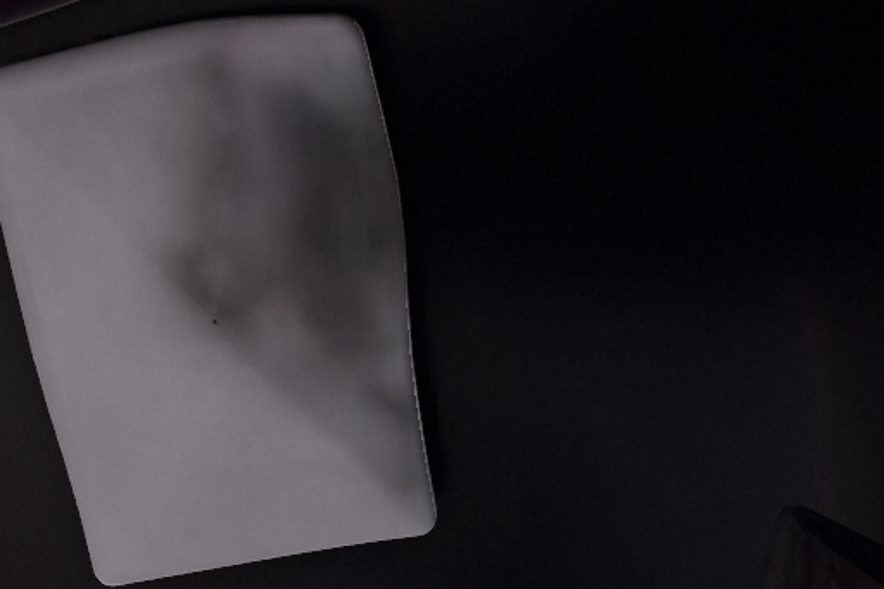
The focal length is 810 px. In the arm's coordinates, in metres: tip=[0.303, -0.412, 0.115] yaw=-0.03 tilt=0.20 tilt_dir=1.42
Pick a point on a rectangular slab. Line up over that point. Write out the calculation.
Rectangular slab: pixel (261, 249)
Where the gripper would land: (339, 313)
Offset right in the image ≈ -0.019 m
Offset up in the image ≈ 0.016 m
Image right, in the arm's axes = (cos(yaw), sin(yaw)) = (cos(-0.03), sin(-0.03)) = (1.000, -0.030)
Image up, in the arm's axes = (-sin(yaw), cos(yaw)) = (0.030, 1.000)
Move = offset right × image right + offset up × image up = -0.019 × (1.000, -0.030) + 0.016 × (0.030, 1.000) = (-0.019, 0.017) m
Target = tip + move = (0.303, -0.412) + (-0.019, 0.017) = (0.284, -0.395) m
Length of the move = √((-0.019)² + 0.017²) = 0.025 m
Lined up to begin with (within 0.02 m)? 0.025 ≥ 0.02, so no
